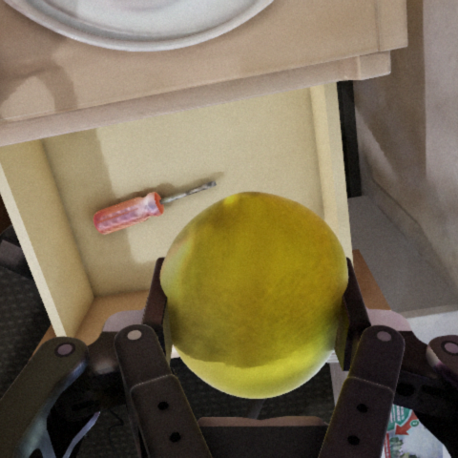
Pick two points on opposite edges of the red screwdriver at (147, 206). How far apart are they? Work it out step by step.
Actual size ≈ 14.8 cm
Endpoints: (94, 225), (216, 183)
Apparent size = √((216 − 94)² + (225 − 183)²) = 129 px
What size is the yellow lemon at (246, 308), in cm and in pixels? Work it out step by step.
Actual size ≈ 6.9 cm
Endpoints: (229, 393), (271, 193)
Apparent size = √((271 − 229)² + (393 − 193)²) = 204 px
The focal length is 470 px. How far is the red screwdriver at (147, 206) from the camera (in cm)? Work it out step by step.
Distance from the camera = focal length × actual size / apparent size = 470 × 14.8 / 129 = 53.9 cm
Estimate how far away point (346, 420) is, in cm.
10.6
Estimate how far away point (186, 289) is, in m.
0.145
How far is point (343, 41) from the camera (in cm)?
31.3
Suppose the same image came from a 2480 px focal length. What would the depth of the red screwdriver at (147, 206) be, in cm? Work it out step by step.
Distance from the camera = focal length × actual size / apparent size = 2480 × 14.8 / 129 = 284.5 cm
